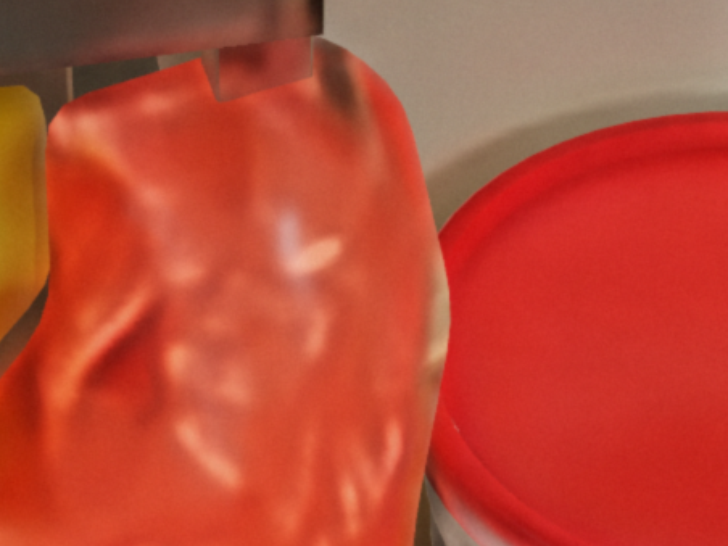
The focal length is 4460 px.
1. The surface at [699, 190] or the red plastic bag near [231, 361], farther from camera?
surface at [699, 190]
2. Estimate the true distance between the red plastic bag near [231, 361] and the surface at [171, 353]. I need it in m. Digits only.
0.02
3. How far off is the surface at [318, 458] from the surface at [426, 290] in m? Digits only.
0.06
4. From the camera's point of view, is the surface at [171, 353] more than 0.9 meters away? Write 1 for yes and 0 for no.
1
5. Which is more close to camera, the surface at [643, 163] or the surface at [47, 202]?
surface at [47, 202]
